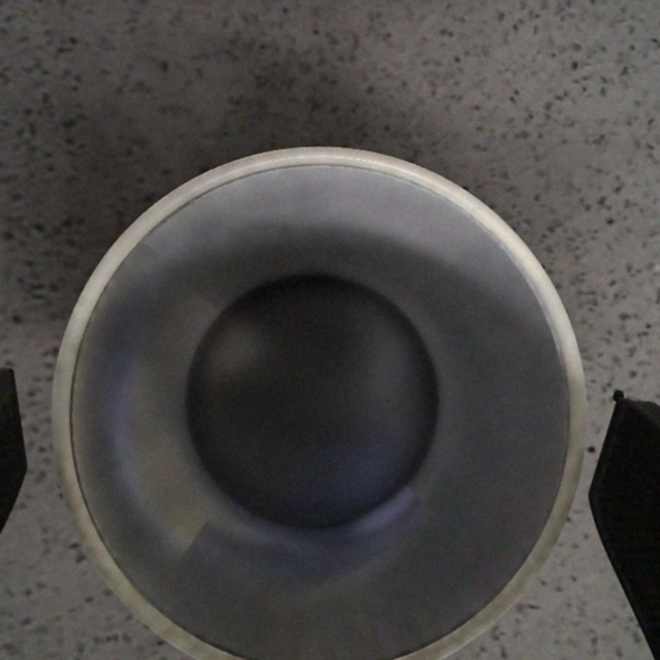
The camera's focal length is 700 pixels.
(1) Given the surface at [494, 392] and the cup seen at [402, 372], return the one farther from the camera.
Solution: The cup seen at [402, 372].
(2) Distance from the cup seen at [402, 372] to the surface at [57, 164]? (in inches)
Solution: Approx. 4.6 inches.
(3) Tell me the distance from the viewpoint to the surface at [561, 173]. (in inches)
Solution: Approx. 8.3 inches.
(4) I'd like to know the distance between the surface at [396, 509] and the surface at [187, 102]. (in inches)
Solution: Approx. 5.2 inches.
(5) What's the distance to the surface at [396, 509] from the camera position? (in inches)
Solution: Approx. 7.2 inches.
